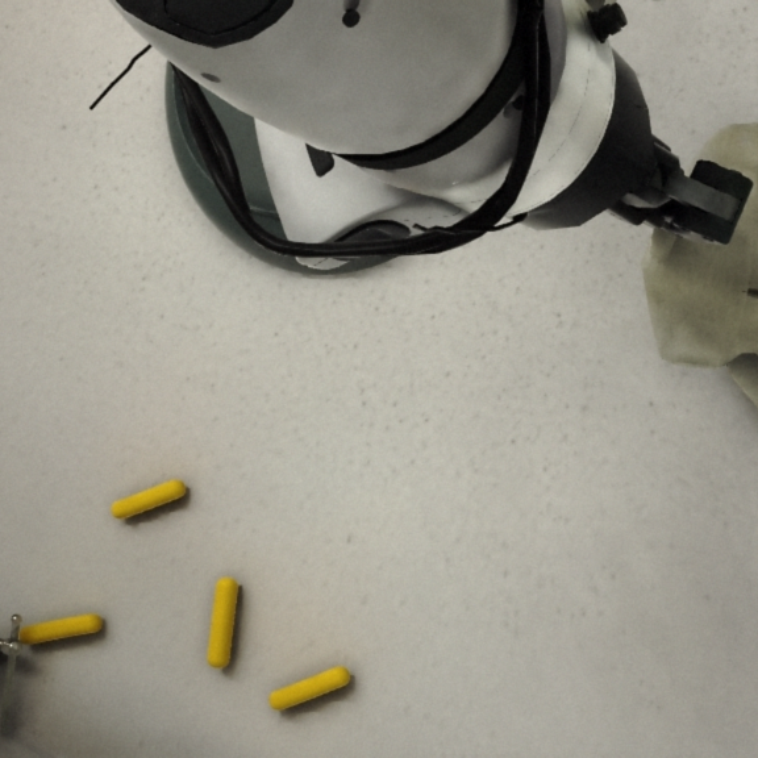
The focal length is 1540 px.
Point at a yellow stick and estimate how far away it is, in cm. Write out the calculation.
Pixel: (224, 602)
Edges: (217, 668), (228, 577)
Size in pixels = sqrt((228 - 217)^2 + (668 - 577)^2) = 92 px
Actual size: about 5.1 cm
Distance from the camera = focal length * actual size / size in pixels = 1540 * 5.1 / 92 = 85.4 cm
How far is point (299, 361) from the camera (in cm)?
89.5
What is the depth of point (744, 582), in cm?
76.6
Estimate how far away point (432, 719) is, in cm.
82.9
